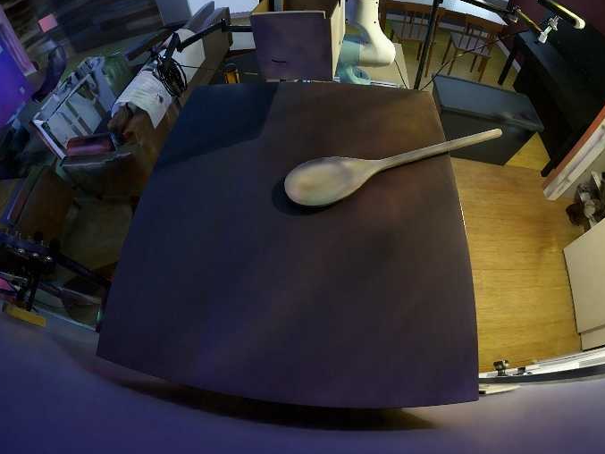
How far away does the wooden spoon at column 299, row 189 sit from the point where this was shot? -> Approx. 29.7 cm
Find the distance between pixel column 259, row 264 and the camera. -> Approx. 26.9 cm
depth from camera for the small open box at column 312, row 3 -> Approx. 32.6 cm
Is the distance from the camera to the cabinet at column 263, row 330 greater than the distance to pixel column 349, row 48? -> No
Is the gap between the camera and pixel column 131, row 260 smaller than 15 cm? -> No
